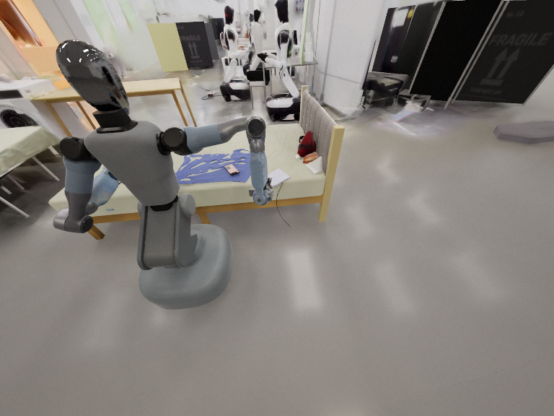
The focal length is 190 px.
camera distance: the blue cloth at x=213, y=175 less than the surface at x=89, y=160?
No

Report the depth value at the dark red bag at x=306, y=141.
1640 mm

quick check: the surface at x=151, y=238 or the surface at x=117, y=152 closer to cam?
The surface at x=117, y=152

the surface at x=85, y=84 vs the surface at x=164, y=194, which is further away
The surface at x=164, y=194

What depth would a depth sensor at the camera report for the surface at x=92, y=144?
721 mm

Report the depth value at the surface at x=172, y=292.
1078 mm

